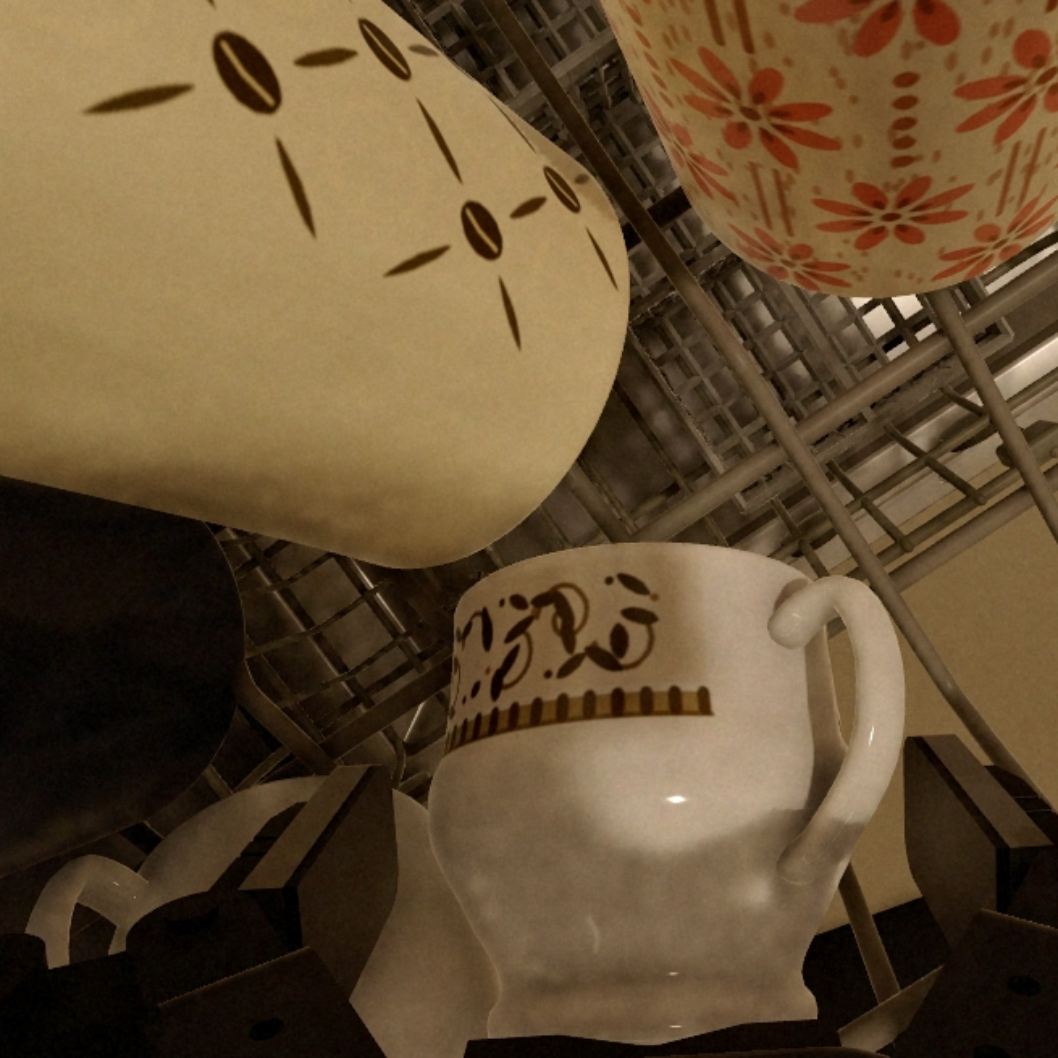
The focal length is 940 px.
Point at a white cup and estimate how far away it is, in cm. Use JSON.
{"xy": [650, 785], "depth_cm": 12.1}
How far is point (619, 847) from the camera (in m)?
0.120
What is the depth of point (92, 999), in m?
0.092
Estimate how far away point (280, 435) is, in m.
0.113
